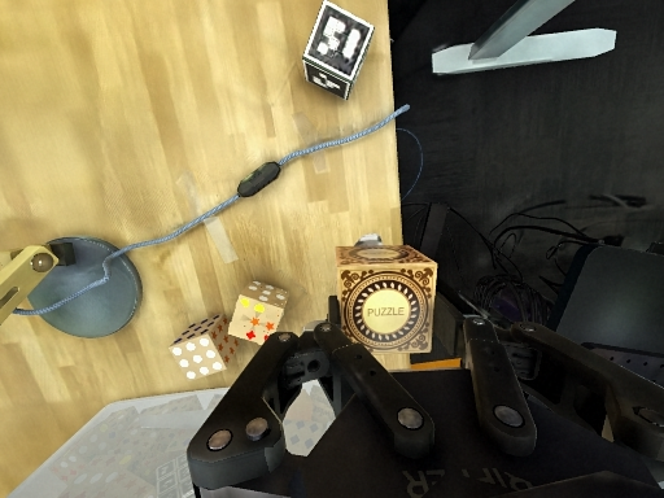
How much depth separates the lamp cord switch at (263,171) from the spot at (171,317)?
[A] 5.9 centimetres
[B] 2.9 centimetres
[A]
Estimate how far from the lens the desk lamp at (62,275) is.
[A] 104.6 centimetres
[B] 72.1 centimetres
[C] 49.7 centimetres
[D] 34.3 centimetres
[D]
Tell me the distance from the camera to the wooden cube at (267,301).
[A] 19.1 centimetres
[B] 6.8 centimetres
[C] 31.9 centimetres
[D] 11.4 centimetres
[C]
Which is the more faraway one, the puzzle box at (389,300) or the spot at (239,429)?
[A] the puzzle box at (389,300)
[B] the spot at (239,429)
[A]
